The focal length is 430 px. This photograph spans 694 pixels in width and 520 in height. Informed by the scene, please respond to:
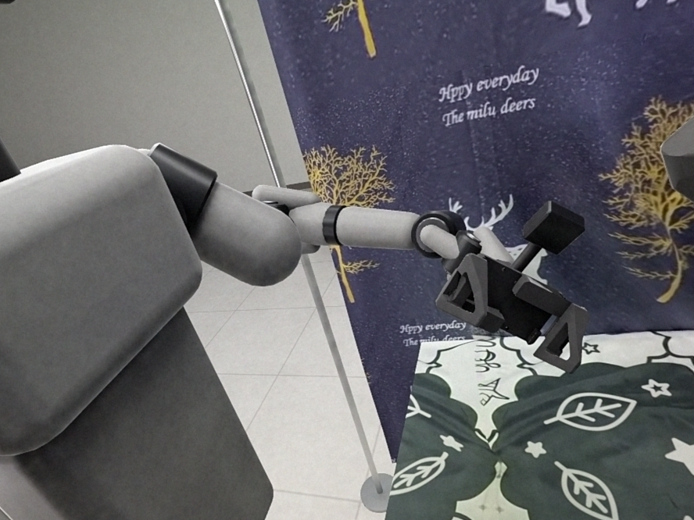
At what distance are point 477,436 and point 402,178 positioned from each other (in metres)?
0.469

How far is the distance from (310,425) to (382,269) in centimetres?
116.7

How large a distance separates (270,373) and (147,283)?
2.003 meters

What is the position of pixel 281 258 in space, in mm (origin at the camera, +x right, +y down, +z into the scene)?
(-64, -1, 419)

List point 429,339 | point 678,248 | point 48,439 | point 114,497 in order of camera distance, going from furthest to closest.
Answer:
1. point 429,339
2. point 678,248
3. point 114,497
4. point 48,439

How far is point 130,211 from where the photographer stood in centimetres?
28.8

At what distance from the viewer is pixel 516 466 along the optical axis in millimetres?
666

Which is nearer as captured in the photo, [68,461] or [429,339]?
[68,461]

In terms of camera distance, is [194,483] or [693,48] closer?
[194,483]

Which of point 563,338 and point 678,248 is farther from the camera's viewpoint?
point 678,248

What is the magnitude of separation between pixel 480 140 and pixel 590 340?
0.471 metres

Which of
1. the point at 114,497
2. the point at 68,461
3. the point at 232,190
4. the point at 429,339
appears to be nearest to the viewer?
the point at 68,461

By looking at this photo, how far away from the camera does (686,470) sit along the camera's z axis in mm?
604

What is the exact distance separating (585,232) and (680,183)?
772 mm

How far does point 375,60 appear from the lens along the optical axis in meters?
0.709

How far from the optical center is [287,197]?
67.8 cm

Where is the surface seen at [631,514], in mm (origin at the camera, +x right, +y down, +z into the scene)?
(378, 338, 570)

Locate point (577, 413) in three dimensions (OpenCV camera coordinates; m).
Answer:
(0.387, 0.258, 0.724)

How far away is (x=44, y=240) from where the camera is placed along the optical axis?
0.230 metres

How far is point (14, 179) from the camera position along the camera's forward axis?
0.823 feet

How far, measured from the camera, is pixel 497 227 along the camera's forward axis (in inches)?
30.40

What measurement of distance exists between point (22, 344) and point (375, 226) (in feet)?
1.513

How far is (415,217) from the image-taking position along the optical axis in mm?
604
